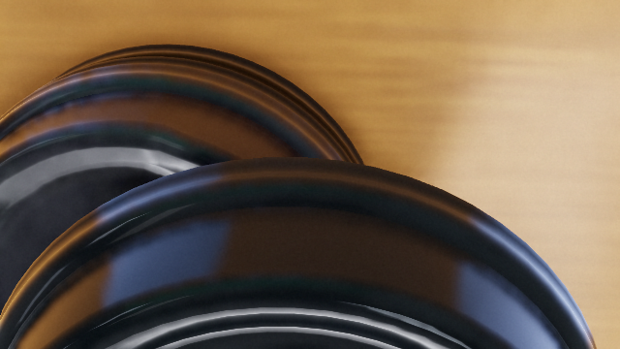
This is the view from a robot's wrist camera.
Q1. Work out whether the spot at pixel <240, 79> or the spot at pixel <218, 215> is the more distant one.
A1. spot at pixel <240, 79>

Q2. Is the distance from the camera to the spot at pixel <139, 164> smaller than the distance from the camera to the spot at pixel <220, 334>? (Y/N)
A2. N

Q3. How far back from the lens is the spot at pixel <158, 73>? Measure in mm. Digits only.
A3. 117

